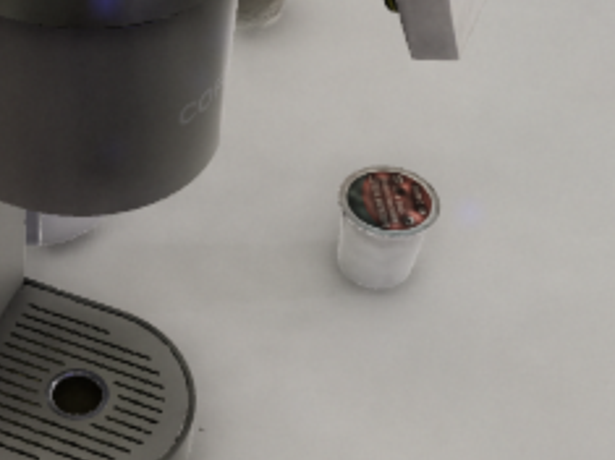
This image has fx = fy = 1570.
The distance from the camera to the white coffee pod located at (401, 213) comes out to 77.4 cm.
From the viewpoint of this photo, the spot at pixel (584, 252) is 83.5 cm away.
The depth of the spot at pixel (286, 456) is 72.0 cm.
From the lens, the spot at pixel (155, 184) is about 54.1 cm away.
The z-distance from the camera to the spot at pixel (372, 160) is 86.5 cm.
